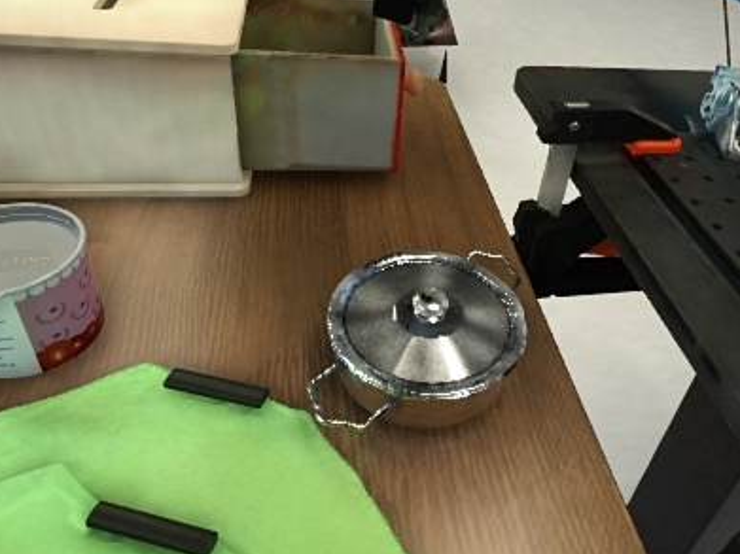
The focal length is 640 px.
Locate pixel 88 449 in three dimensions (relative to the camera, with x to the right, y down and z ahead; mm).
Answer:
(-116, 71, 300)

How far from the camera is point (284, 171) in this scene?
0.467 metres

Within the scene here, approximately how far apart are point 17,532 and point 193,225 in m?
0.198

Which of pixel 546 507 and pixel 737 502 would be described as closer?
pixel 546 507

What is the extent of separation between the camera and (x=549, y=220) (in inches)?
17.72

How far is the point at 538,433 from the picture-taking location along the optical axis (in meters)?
0.308

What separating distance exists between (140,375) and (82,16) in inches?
8.27

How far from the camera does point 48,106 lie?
0.395 metres

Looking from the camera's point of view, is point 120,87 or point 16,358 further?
point 120,87

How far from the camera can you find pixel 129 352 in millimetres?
342

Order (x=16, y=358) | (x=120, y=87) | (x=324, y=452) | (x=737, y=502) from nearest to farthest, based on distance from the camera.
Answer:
(x=324, y=452)
(x=16, y=358)
(x=120, y=87)
(x=737, y=502)

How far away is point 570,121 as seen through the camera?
0.393 metres

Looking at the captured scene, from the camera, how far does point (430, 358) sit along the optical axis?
298mm

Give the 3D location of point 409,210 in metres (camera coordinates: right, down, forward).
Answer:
(0.029, -0.046, 0.438)

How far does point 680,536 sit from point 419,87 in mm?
390

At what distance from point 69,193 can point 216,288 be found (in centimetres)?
12.8

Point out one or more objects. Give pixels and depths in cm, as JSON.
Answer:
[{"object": "silver lid", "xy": [451, 311], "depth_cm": 31.8}, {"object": "pot", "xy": [453, 411], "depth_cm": 29.9}, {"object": "can", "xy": [53, 333], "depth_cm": 32.2}, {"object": "wooden box", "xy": [80, 31], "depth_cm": 36.8}]

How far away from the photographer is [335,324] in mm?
312
